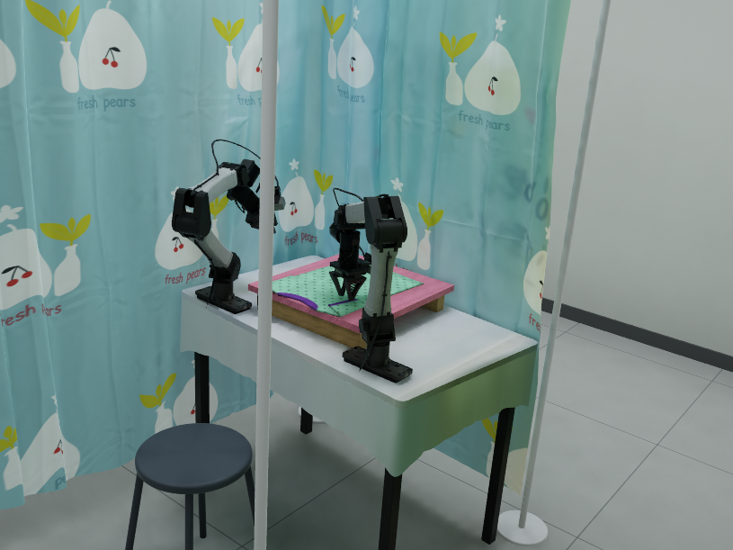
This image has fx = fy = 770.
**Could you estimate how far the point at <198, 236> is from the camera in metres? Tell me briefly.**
2.18 metres or so.

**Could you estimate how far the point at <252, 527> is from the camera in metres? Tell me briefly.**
2.58 metres or so.

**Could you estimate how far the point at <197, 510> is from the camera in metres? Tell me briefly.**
2.64 metres or so.

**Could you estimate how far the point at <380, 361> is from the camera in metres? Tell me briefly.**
2.06 metres or so.

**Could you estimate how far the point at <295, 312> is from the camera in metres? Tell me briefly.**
2.32 metres or so.

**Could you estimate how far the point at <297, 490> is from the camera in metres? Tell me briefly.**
2.78 metres or so.

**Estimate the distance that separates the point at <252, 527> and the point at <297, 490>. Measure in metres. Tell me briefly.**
0.25 metres

